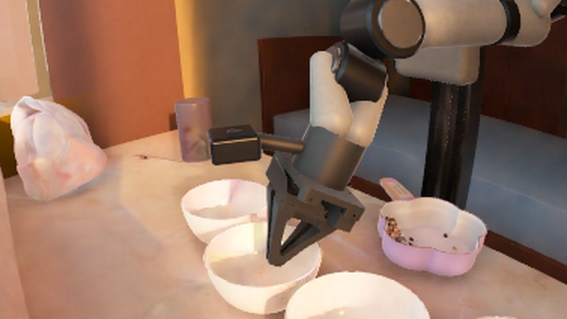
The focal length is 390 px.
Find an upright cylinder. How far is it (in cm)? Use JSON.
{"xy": [193, 122], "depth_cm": 75.0}
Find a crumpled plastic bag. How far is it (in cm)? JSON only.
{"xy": [51, 133], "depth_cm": 67.1}
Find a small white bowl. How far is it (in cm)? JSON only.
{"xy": [388, 315], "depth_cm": 32.4}
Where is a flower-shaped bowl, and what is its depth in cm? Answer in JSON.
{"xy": [466, 227], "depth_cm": 45.3}
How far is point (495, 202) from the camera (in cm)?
124.9
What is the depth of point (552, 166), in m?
1.363
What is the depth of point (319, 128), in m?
0.320
